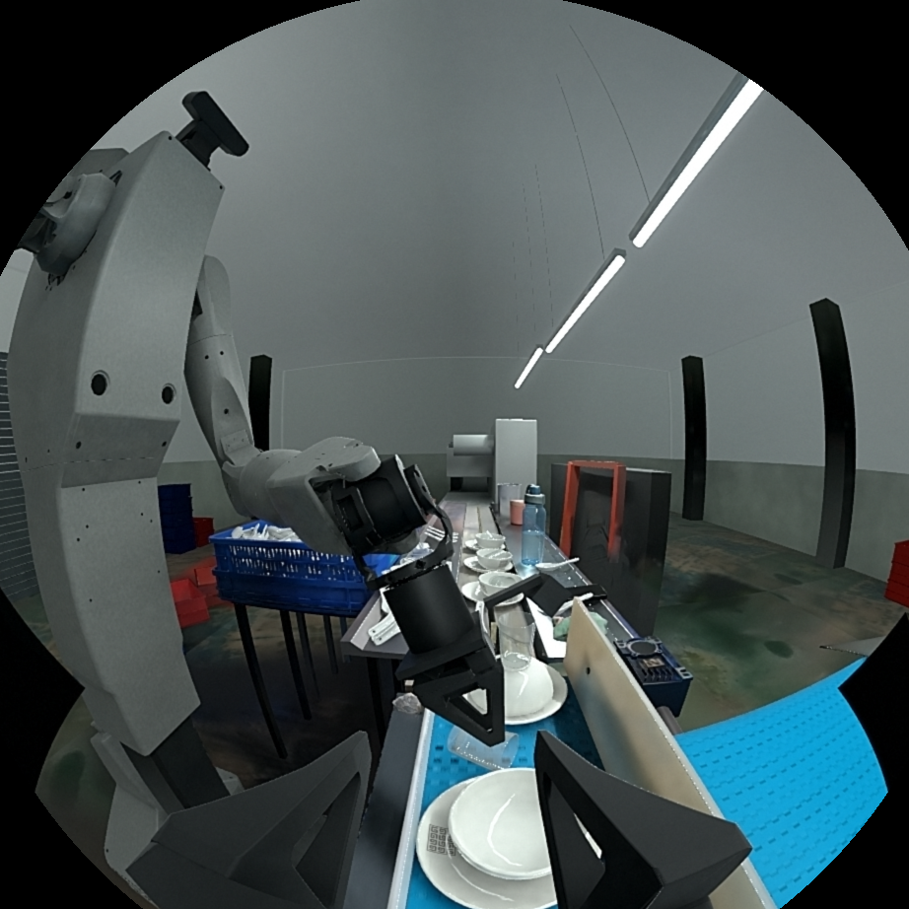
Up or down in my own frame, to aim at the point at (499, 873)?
down
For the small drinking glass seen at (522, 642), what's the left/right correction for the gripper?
7.7 centimeters to the right
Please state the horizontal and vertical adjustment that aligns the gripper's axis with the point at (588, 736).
15.6 centimeters to the right, 22.1 centimeters down
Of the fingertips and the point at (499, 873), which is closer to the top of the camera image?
the fingertips
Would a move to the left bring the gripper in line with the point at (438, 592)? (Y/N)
Y
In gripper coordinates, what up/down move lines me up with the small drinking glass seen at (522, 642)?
11.6 centimeters down
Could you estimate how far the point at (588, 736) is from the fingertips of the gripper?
35.2 centimeters
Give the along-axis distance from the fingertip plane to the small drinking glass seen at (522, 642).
29.5 centimeters
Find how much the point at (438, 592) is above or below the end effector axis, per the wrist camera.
0.3 centimeters up
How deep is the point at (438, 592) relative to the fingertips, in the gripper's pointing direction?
15.3 centimeters
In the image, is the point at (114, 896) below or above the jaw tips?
below
